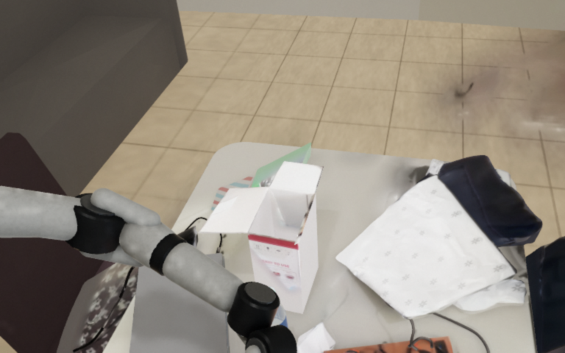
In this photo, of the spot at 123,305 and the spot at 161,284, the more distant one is the spot at 123,305.
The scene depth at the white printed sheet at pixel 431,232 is 4.3 ft.
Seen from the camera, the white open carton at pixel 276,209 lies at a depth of 4.0 ft.
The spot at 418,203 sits 4.4 ft from the camera.
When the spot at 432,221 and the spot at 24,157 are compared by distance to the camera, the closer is the spot at 432,221.
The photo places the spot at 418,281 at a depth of 4.1 ft.
